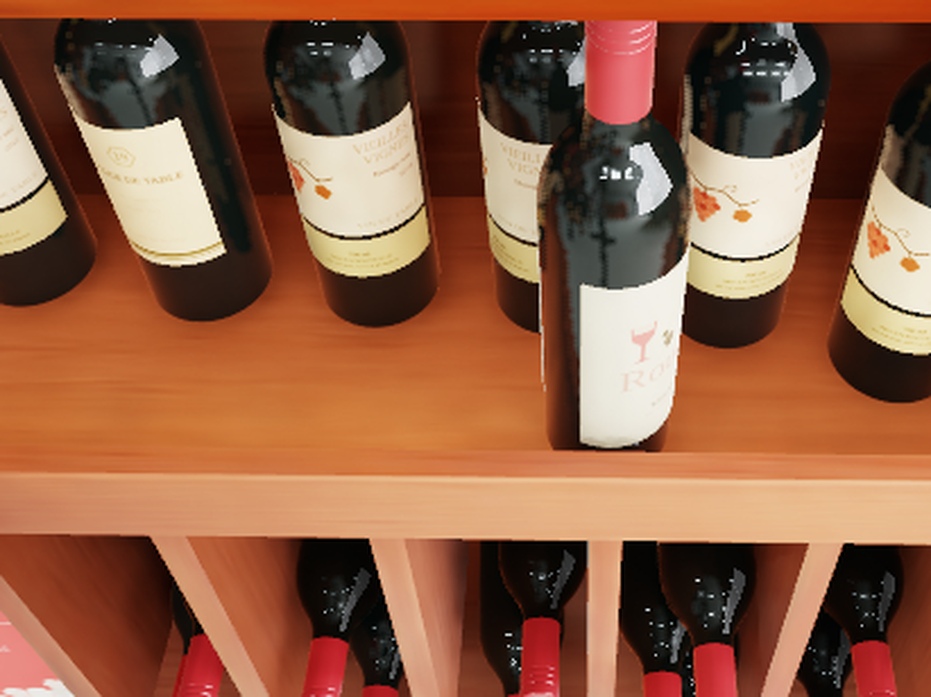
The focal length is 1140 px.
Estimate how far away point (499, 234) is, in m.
0.639
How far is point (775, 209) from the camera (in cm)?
59.2
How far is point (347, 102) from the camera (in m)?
0.558
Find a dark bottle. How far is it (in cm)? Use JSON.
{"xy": [929, 198], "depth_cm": 53.5}
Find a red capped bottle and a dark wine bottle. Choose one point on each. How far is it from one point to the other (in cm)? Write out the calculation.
Red capped bottle: pixel (630, 288), depth ≈ 50.0 cm
Dark wine bottle: pixel (329, 89), depth ≈ 55.2 cm
Gap across the image ≈ 17.0 cm
Depth gap = 55.2 - 50.0 = 5.2 cm
Total distance = sqrt(gap across the image^2 + depth gap^2) = sqrt(17.0^2 + 5.2^2) = 17.8 cm
